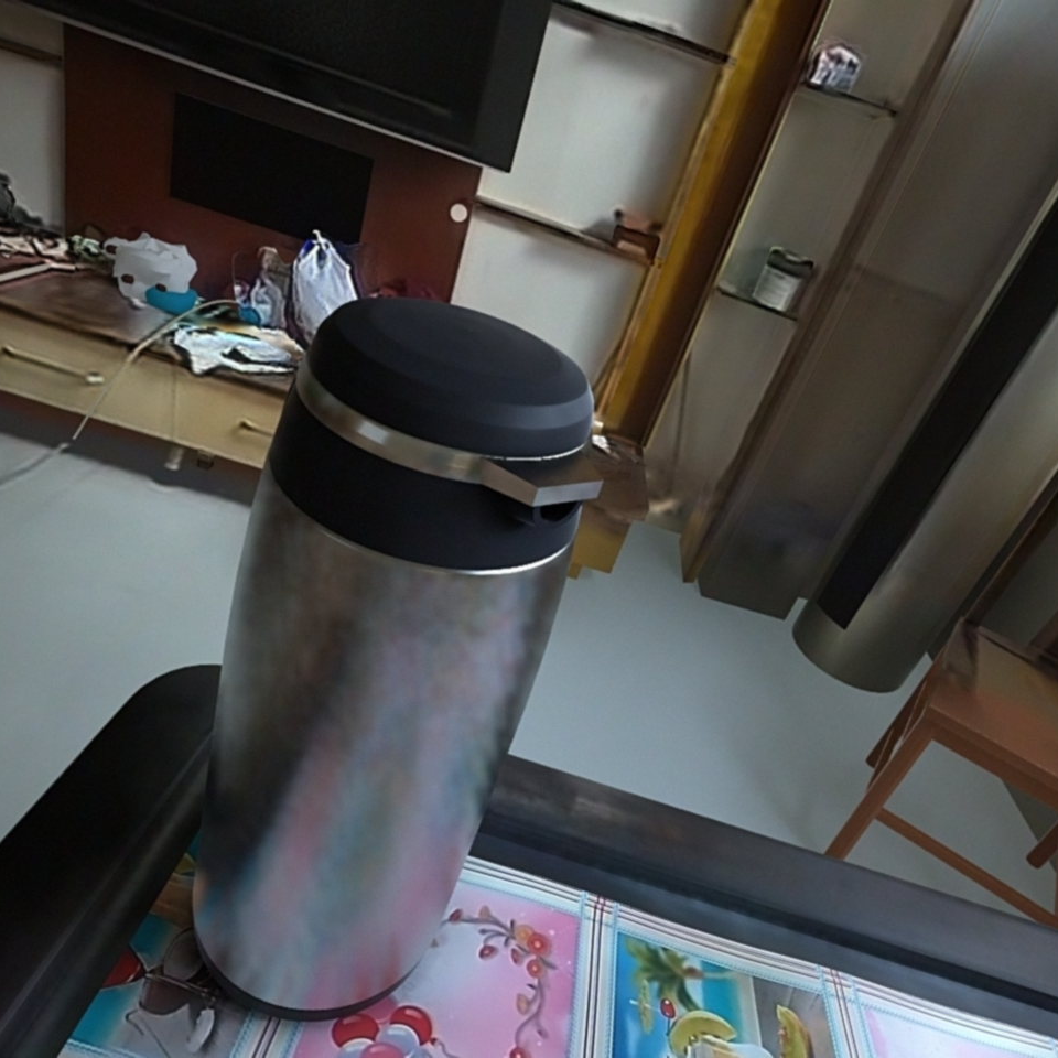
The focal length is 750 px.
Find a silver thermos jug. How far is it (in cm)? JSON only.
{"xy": [424, 576], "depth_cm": 23.1}
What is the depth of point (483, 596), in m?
0.241
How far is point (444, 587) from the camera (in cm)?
23.4
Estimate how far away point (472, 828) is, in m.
0.326
